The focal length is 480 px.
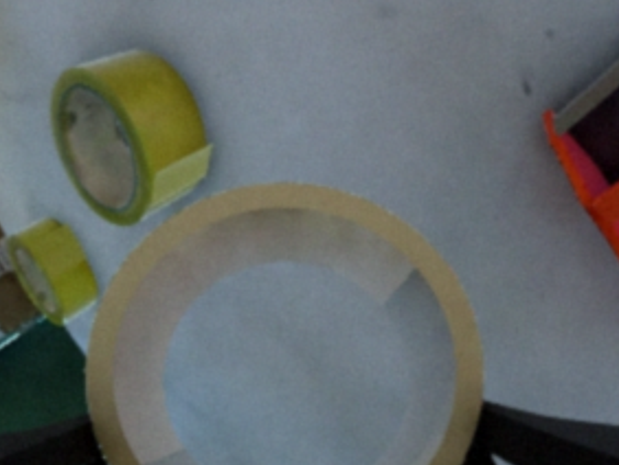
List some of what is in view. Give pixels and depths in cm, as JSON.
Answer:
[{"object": "yellow tape roll", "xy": [99, 165], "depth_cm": 30.5}]

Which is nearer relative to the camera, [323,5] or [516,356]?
[323,5]

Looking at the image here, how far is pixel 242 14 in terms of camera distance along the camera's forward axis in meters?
0.22

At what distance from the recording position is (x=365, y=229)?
0.11m

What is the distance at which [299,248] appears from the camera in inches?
5.61

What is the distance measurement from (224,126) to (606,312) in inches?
8.73

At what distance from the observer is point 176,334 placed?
0.41 metres

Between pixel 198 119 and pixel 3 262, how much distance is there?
829 mm

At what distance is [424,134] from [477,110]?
0.03 metres

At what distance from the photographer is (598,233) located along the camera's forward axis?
0.18 meters

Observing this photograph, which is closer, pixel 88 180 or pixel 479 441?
pixel 479 441

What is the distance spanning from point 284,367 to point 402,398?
3.68 inches

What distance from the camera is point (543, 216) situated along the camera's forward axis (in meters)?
0.19

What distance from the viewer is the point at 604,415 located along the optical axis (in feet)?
0.72

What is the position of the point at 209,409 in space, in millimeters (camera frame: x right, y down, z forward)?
(-98, 179, 456)

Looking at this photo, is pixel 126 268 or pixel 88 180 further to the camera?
pixel 88 180

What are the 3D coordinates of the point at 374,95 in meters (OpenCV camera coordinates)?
(0.029, -0.060, 0.206)

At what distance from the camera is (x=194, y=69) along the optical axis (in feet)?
0.83
